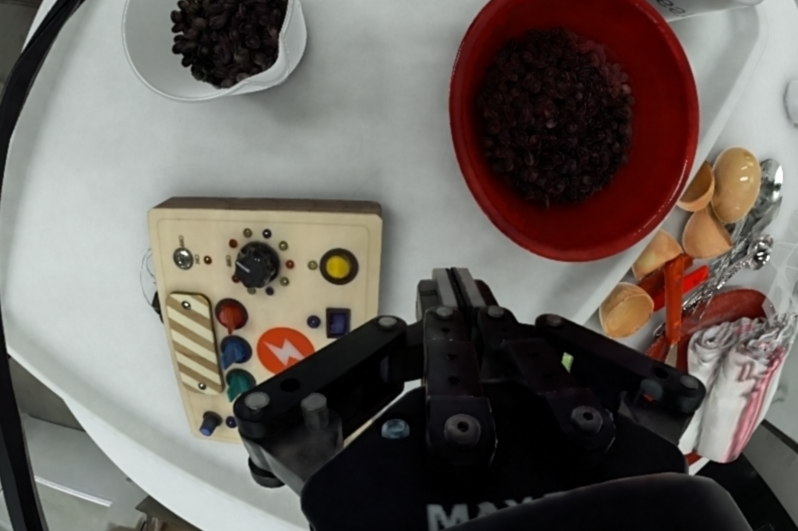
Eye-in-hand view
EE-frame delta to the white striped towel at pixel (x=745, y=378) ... Right by 28.3 centimeters, down by 10.9 centimeters and forward by 3.0 centimeters.
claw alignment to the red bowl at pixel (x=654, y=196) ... Right by 14.2 centimeters and up by 3.2 centimeters.
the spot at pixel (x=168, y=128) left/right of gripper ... Left.
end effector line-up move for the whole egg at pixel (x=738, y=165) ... Right by 24.2 centimeters and up by 6.0 centimeters.
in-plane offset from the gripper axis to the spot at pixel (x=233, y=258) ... Left by 12.0 centimeters and down by 1.3 centimeters.
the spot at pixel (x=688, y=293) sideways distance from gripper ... Right by 25.0 centimeters.
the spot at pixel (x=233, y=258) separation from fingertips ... 13.7 centimeters.
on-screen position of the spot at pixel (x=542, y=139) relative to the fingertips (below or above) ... Above.
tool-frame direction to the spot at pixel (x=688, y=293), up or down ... Down.
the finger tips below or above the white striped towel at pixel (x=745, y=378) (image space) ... Above.
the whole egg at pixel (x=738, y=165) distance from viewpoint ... 21.8 centimeters.
